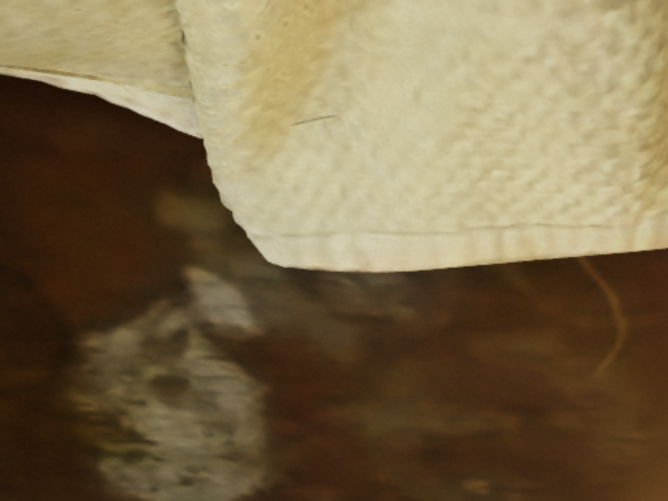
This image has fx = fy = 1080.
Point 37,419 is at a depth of 29 centimeters.
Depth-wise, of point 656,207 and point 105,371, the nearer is point 656,207.
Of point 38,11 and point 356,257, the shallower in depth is point 38,11.
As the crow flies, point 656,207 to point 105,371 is 15 centimeters.
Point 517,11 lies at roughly 16 centimeters from the camera.
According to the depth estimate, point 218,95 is 18 centimeters from the camera.
